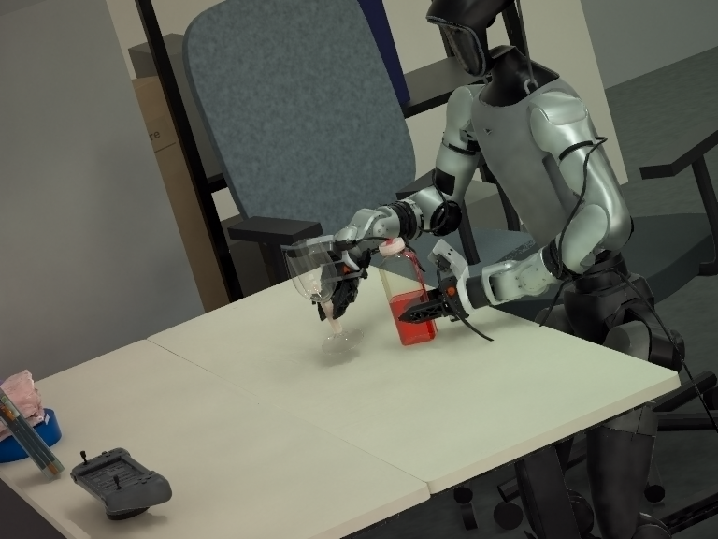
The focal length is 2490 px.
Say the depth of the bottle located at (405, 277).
~12.4 ft.
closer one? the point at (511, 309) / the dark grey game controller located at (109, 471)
The dark grey game controller located at (109, 471).
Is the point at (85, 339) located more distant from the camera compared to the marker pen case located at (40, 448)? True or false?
True.
